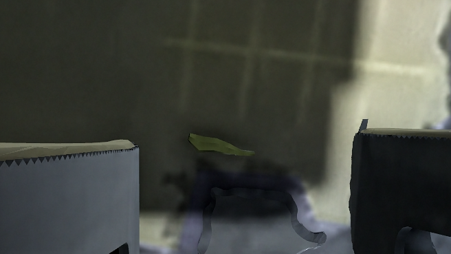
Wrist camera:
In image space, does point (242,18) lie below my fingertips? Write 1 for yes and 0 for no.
0
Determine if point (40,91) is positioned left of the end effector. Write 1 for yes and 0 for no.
1
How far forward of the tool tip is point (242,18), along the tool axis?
2.0 cm
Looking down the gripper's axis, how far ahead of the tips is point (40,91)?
2.0 cm
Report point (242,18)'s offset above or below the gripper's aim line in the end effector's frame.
up by 1.9 cm
